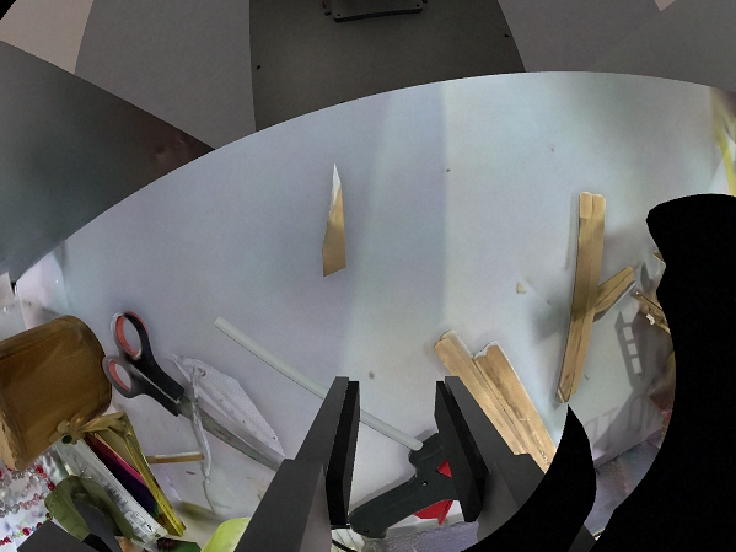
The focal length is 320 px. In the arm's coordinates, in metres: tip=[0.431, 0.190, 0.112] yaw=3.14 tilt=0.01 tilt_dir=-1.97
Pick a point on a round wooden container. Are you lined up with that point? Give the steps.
Round wooden container: pixel (54, 386)
Spot straight below the gripper: (389, 323)
Offset right in the picture: about -0.229 m
Offset up in the picture: about -0.036 m
Picture right, in the arm's axes = (cos(yaw), sin(yaw)) = (cos(3.14), sin(3.14)) = (-1.000, 0.002)
Picture up, in the arm's axes = (-sin(yaw), cos(yaw)) = (-0.002, -1.000)
Move = offset right * picture right + offset up * picture up = -0.229 * (-1.000, 0.002) + (-0.036) * (-0.002, -1.000) = (0.229, 0.036) m
New position = tip + move = (0.431, 0.190) + (0.229, 0.036) = (0.660, 0.226) m
Distance to move = sqrt(0.229^2 + 0.036^2) = 0.232 m
Lined up (within 0.02 m)? 0.232 >= 0.02, so no
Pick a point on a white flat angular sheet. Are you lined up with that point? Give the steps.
White flat angular sheet: pixel (214, 380)
Spot straight below the gripper: (389, 323)
Offset right in the picture: about -0.117 m
Offset up in the picture: about -0.040 m
Picture right, in the arm's axes = (cos(yaw), sin(yaw)) = (cos(3.14), sin(3.14)) = (-1.000, 0.002)
Picture up, in the arm's axes = (-sin(yaw), cos(yaw)) = (-0.002, -1.000)
Move = offset right * picture right + offset up * picture up = -0.117 * (-1.000, 0.002) + (-0.040) * (-0.002, -1.000) = (0.117, 0.040) m
New position = tip + move = (0.431, 0.190) + (0.117, 0.040) = (0.548, 0.230) m
Distance to move = sqrt(0.117^2 + 0.040^2) = 0.124 m
Lined up (within 0.02 m)? 0.124 >= 0.02, so no
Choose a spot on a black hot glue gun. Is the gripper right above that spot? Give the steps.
Black hot glue gun: pixel (407, 497)
Spot straight below the gripper: (389, 323)
Offset right in the picture: about 0.012 m
Offset up in the picture: about -0.116 m
Picture right, in the arm's axes = (cos(yaw), sin(yaw)) = (cos(3.14), sin(3.14)) = (-1.000, 0.002)
Picture up, in the arm's axes = (-sin(yaw), cos(yaw)) = (-0.002, -1.000)
Move = offset right * picture right + offset up * picture up = 0.012 * (-1.000, 0.002) + (-0.116) * (-0.002, -1.000) = (-0.012, 0.116) m
New position = tip + move = (0.431, 0.190) + (-0.012, 0.116) = (0.419, 0.306) m
Distance to move = sqrt((-0.012)^2 + 0.116^2) = 0.117 m
Lined up (within 0.02 m)? 0.117 >= 0.02, so no
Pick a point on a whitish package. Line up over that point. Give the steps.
Whitish package: pixel (80, 456)
Spot straight below the gripper: (389, 323)
Offset right in the picture: about -0.273 m
Offset up in the picture: about -0.122 m
Picture right, in the arm's axes = (cos(yaw), sin(yaw)) = (cos(3.14), sin(3.14)) = (-1.000, 0.002)
Picture up, in the arm's axes = (-sin(yaw), cos(yaw)) = (-0.002, -1.000)
Move = offset right * picture right + offset up * picture up = -0.273 * (-1.000, 0.002) + (-0.122) * (-0.002, -1.000) = (0.273, 0.121) m
New position = tip + move = (0.431, 0.190) + (0.273, 0.121) = (0.704, 0.311) m
Distance to move = sqrt(0.273^2 + 0.121^2) = 0.299 m
Lined up already (within 0.02 m)? 0.299 >= 0.02, so no
